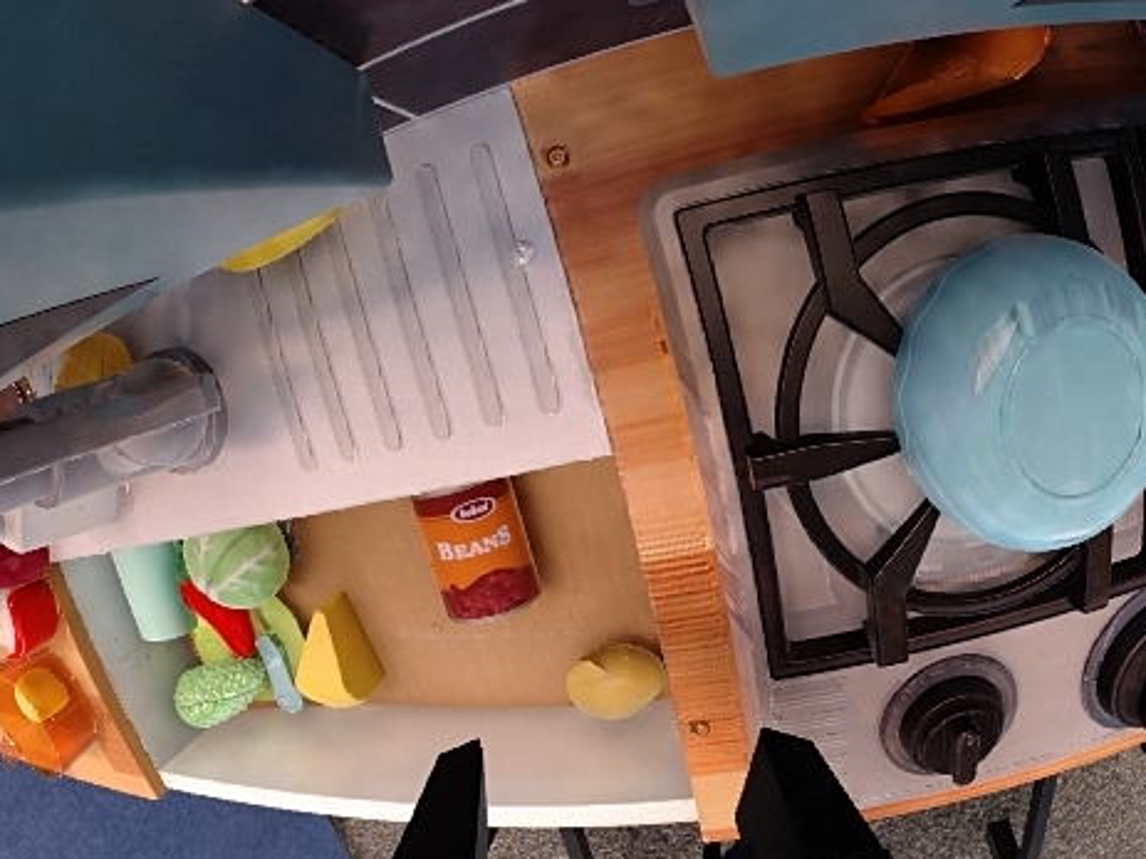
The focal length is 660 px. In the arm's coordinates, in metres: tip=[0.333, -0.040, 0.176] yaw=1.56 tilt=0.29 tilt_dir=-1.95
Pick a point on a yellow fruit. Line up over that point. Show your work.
Yellow fruit: at (620, 677)
Going straight down, the gripper lands at: (661, 594)
Offset right in the picture ≈ -0.017 m
Offset up in the picture ≈ -0.070 m
Picture right, in the arm's axes = (cos(yaw), sin(yaw)) = (cos(1.56), sin(1.56)) = (0.011, 1.000)
Picture up, in the arm's axes = (-sin(yaw), cos(yaw)) = (-1.000, 0.011)
Move = offset right * picture right + offset up * picture up = -0.017 * (0.011, 1.000) + (-0.070) * (-1.000, 0.011) = (0.070, -0.018) m
Target = tip + move = (0.333, -0.040) + (0.070, -0.018) = (0.403, -0.058) m
Length of the move = sqrt(0.070^2 + (-0.018)^2) = 0.072 m
Lined up already (within 0.02 m)? 0.072 >= 0.02, so no
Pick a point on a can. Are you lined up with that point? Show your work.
Can: at (464, 543)
Going straight down, the gripper lands at: (661, 594)
Offset right in the picture ≈ -0.083 m
Offset up in the picture ≈ -0.010 m (as if seen from straight overhead; perspective puts the point's pixel above the landing spot)
Picture right, in the arm's axes = (cos(yaw), sin(yaw)) = (cos(1.56), sin(1.56)) = (0.011, 1.000)
Picture up, in the arm's axes = (-sin(yaw), cos(yaw)) = (-1.000, 0.011)
Move = offset right * picture right + offset up * picture up = -0.083 * (0.011, 1.000) + (-0.010) * (-1.000, 0.011) = (0.009, -0.083) m
Target = tip + move = (0.333, -0.040) + (0.009, -0.083) = (0.342, -0.123) m
Length of the move = sqrt(0.009^2 + (-0.083)^2) = 0.083 m
Lined up (within 0.02 m)? 0.083 >= 0.02, so no
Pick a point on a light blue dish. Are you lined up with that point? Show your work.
Light blue dish: at (1008, 355)
Going straight down, the gripper lands at: (661, 594)
Offset right in the picture ≈ 0.071 m
Offset up in the picture ≈ 0.086 m
Picture right, in the arm's axes = (cos(yaw), sin(yaw)) = (cos(1.56), sin(1.56)) = (0.011, 1.000)
Picture up, in the arm's axes = (-sin(yaw), cos(yaw)) = (-1.000, 0.011)
Move = offset right * picture right + offset up * picture up = 0.071 * (0.011, 1.000) + 0.086 * (-1.000, 0.011) = (-0.085, 0.072) m
Target = tip + move = (0.333, -0.040) + (-0.085, 0.072) = (0.248, 0.032) m
Length of the move = sqrt((-0.085)^2 + 0.072^2) = 0.111 m
Lined up (within 0.02 m)? 0.111 >= 0.02, so no
